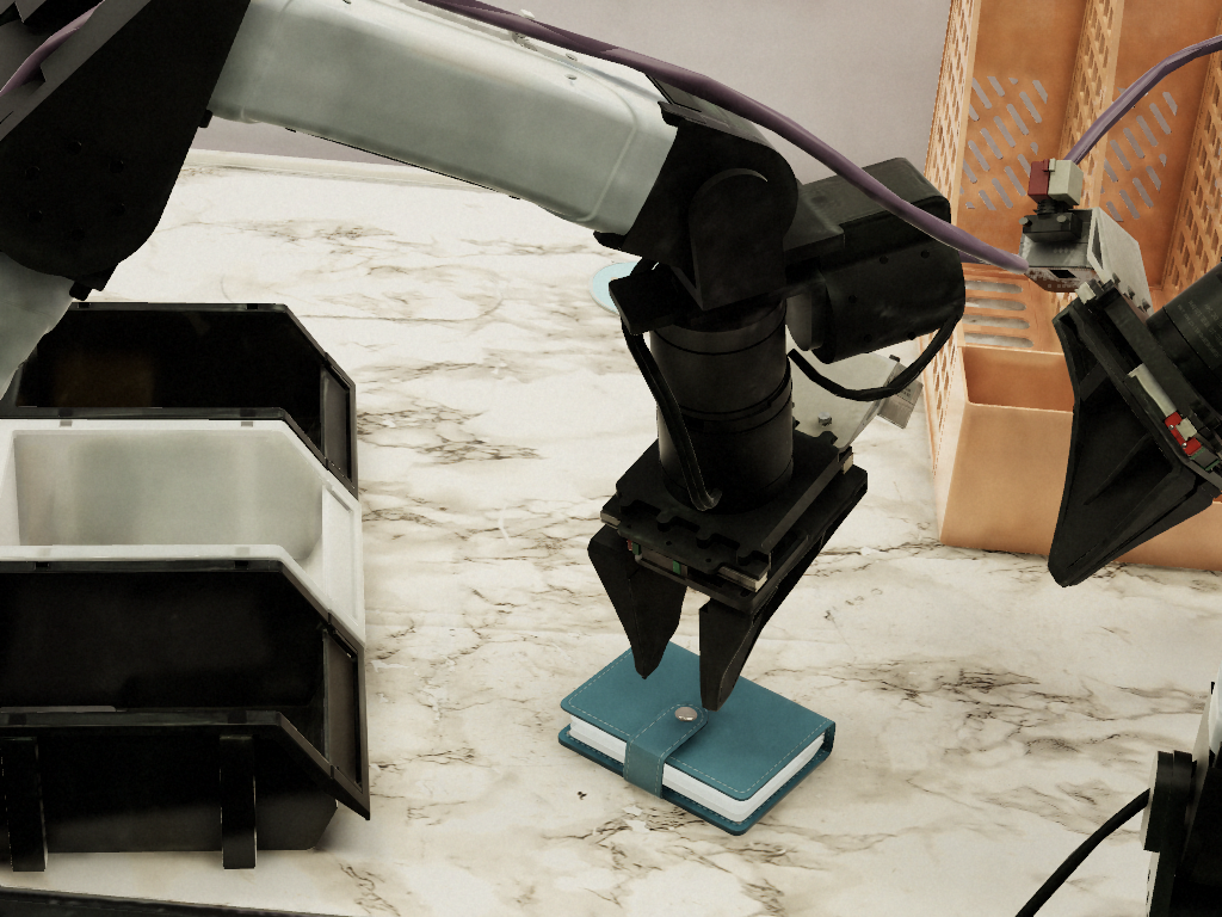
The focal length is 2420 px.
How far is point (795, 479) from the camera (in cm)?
104.4
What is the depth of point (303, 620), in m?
1.117
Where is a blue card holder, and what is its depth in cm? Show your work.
Pixel: (649, 746)
Edges: (587, 680), (796, 785)
Apparent span = √((796 − 587)² + (785 − 680)²) = 234 px
Real span ≈ 11.0 cm
Distance = focal length × real span / apparent span = 2420 × 11.0 / 234 = 113.8 cm
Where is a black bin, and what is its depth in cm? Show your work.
Pixel: (179, 769)
Edges: (183, 560), (185, 851)
Apparent span = √((185 − 183)² + (851 − 560)²) = 291 px
Real span ≈ 13.3 cm
Distance = focal length × real span / apparent span = 2420 × 13.3 / 291 = 110.6 cm
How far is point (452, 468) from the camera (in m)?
1.333
